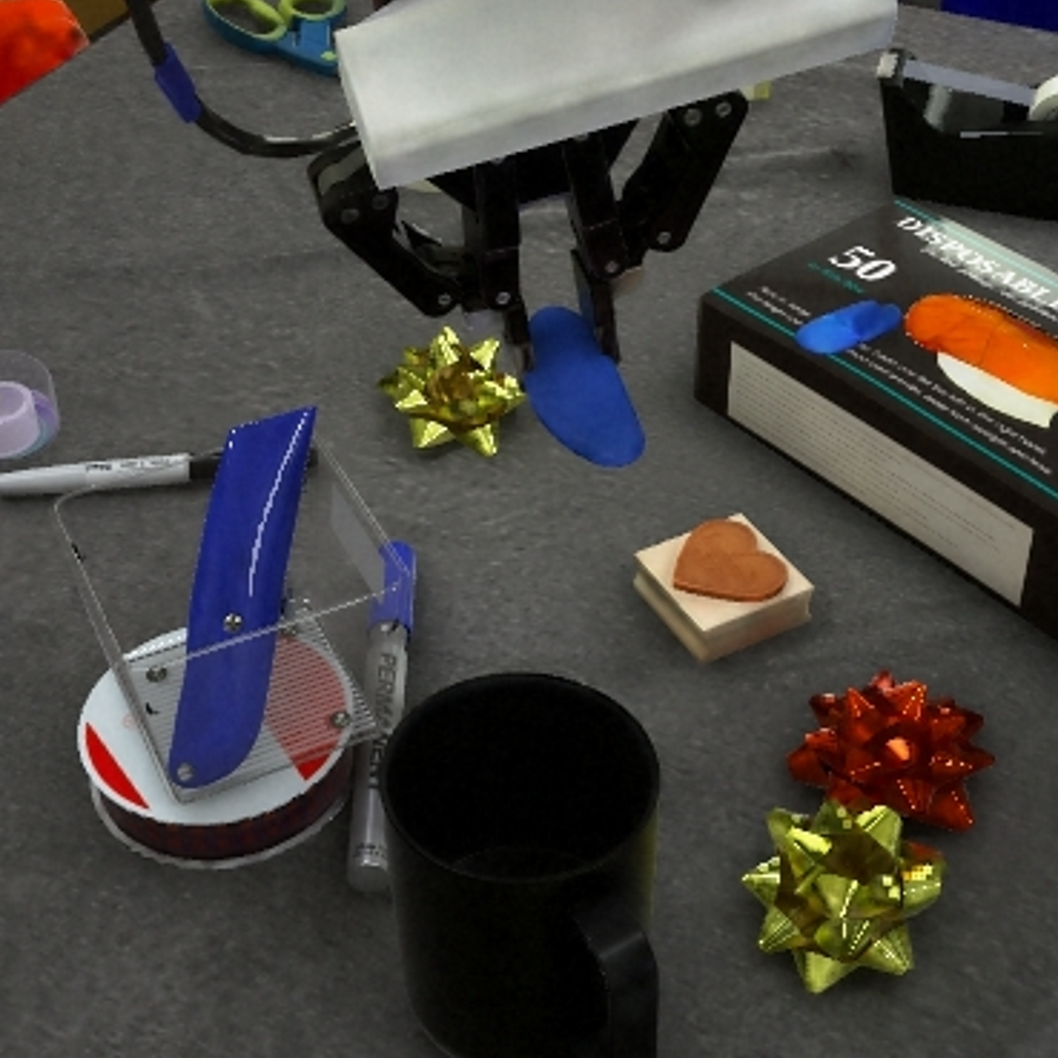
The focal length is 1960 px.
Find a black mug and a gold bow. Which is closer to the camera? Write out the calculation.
Black mug: at (569, 904), depth ~ 54.8 cm
Gold bow: at (838, 913), depth ~ 62.9 cm
Comparison: 54.8 < 62.9
Closer to the camera: black mug
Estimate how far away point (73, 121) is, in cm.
112.2
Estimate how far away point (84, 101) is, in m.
1.141
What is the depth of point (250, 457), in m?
0.698
